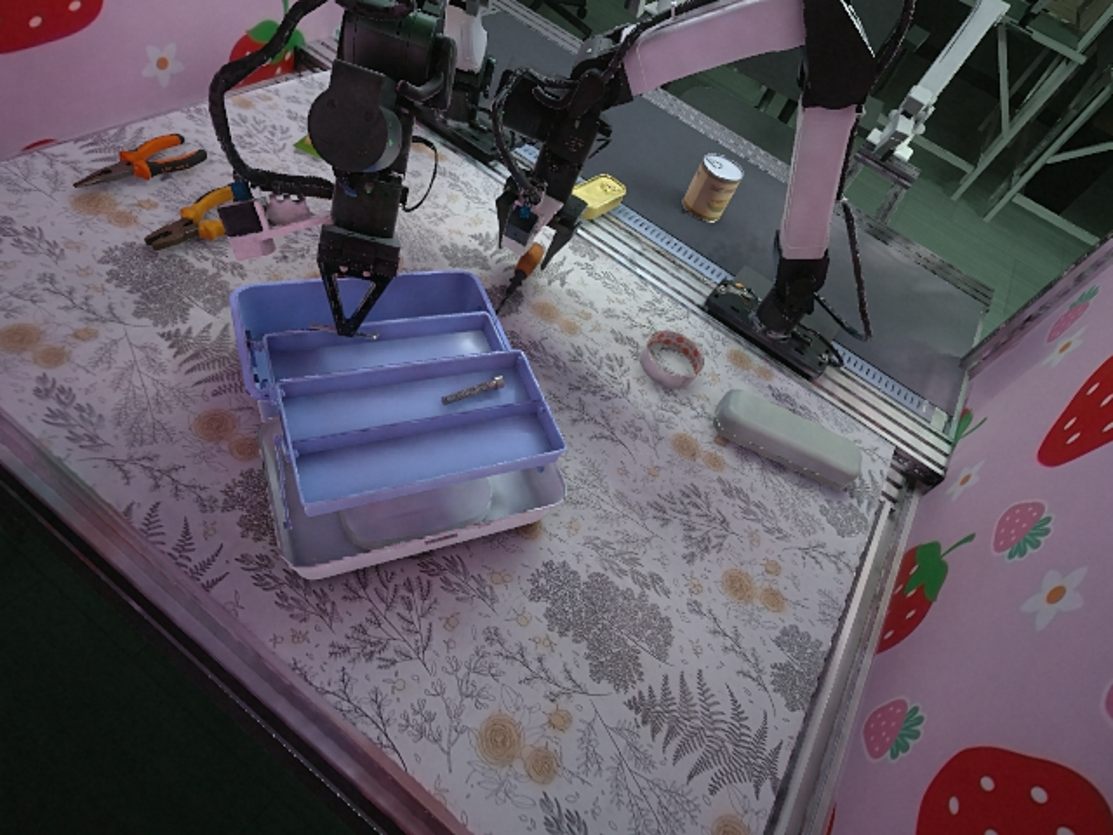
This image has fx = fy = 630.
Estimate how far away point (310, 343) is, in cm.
61.9
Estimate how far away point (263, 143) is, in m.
0.90
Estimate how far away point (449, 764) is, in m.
0.51
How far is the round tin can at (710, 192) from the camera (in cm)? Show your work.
Real size ~ 11.0 cm
Opposite edges: (697, 219), (727, 158)
Size in the image = sqrt((727 - 697)**2 + (219 - 158)**2) = 68 px
Depth = focal length * real size / size in the image = 630 * 11.0 / 68 = 101.9 cm
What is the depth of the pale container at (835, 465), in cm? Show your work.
Real size ~ 19.5 cm
Opposite edges: (716, 405), (860, 472)
Size in the image = sqrt((860 - 716)**2 + (472 - 405)**2) = 159 px
Depth = focal length * real size / size in the image = 630 * 19.5 / 159 = 77.3 cm
